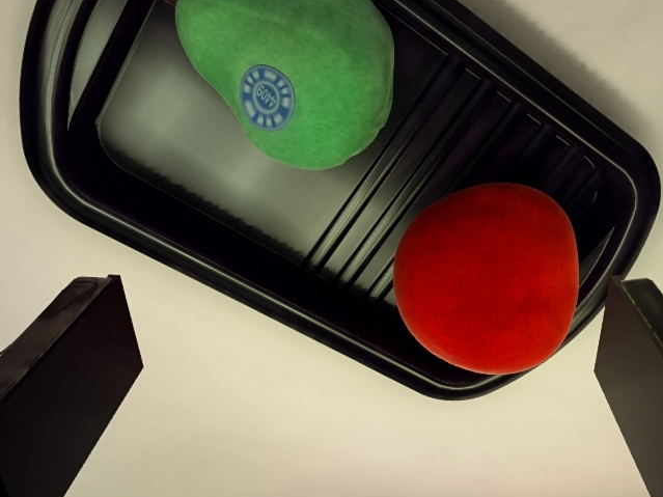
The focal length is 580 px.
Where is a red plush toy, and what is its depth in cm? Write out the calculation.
Location: (471, 288)
Edge pixels: (486, 183), (486, 373)
Size in pixels = 373 - 183 = 190 px
Actual size ≈ 7.4 cm
Distance from the camera = focal length × actual size / size in pixels = 580 × 7.4 / 190 = 22.6 cm
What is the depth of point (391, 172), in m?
0.263
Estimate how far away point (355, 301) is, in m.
0.290
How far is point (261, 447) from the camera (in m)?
0.332
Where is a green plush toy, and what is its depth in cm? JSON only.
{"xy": [313, 111], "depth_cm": 18.6}
